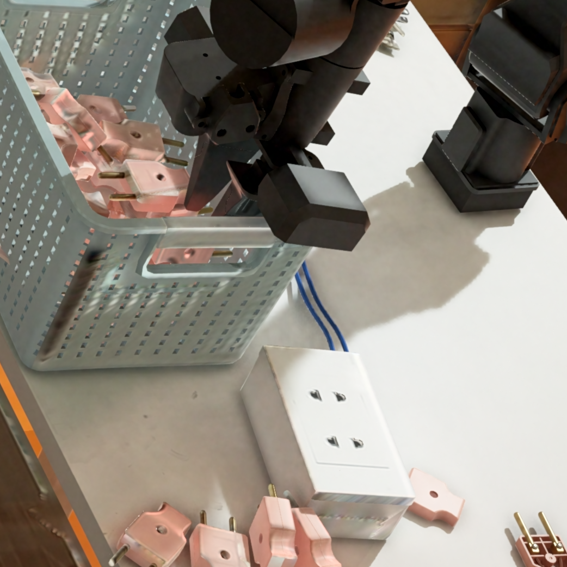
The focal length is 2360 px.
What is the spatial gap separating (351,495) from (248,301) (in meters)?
0.142

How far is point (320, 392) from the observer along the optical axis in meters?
1.456

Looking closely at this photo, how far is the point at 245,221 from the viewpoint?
138.8 cm

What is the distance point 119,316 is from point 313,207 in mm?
150

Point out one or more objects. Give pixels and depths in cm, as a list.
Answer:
- white outlet box [314, 410]: 144.2 cm
- pink plug [146, 540]: 134.8 cm

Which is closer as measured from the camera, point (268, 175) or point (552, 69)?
point (268, 175)

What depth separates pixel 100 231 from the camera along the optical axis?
1340mm

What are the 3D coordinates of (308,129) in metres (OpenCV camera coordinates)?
(0.015, -0.091, 1.393)

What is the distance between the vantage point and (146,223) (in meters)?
1.352

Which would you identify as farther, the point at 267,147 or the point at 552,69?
the point at 552,69

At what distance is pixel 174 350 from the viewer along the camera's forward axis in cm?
149.7

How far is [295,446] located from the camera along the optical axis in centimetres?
141.6

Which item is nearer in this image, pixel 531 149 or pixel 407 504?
pixel 407 504

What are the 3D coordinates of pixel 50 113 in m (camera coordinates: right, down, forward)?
(-0.150, -0.109, 1.517)

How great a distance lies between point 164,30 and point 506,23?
235 millimetres

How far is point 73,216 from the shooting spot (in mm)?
1360

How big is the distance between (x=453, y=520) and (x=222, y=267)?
8.71 inches

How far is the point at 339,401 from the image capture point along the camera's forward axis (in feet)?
4.778
